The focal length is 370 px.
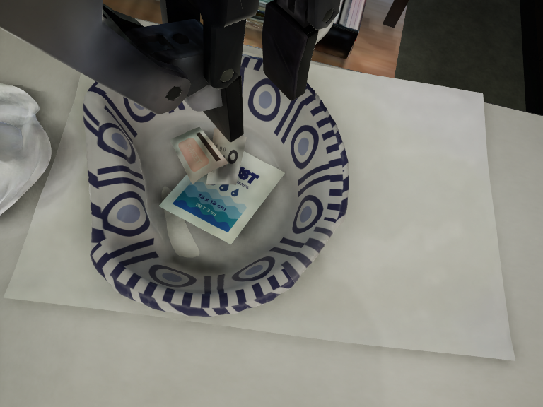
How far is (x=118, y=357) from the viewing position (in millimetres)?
191

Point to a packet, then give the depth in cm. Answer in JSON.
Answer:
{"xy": [192, 150], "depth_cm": 22.2}

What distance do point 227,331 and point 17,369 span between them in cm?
10.4

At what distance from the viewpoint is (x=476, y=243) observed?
0.23 metres

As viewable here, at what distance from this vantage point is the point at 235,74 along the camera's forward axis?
0.12 m

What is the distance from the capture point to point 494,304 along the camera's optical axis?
0.722ft

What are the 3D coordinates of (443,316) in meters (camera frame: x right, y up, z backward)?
(0.099, -0.065, -0.215)

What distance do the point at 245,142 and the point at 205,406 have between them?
15.0 centimetres

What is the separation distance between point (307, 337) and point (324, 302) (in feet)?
0.07

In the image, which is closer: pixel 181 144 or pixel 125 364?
pixel 125 364

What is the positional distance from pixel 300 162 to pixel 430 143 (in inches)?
3.97

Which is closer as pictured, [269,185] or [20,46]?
[269,185]

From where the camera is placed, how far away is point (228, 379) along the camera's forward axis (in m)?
0.19

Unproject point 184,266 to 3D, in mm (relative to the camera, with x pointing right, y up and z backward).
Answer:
(-48, -35, -206)

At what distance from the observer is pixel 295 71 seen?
0.15 metres

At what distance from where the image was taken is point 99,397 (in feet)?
0.60

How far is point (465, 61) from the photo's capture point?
1.46 meters

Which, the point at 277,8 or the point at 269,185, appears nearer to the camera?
the point at 277,8
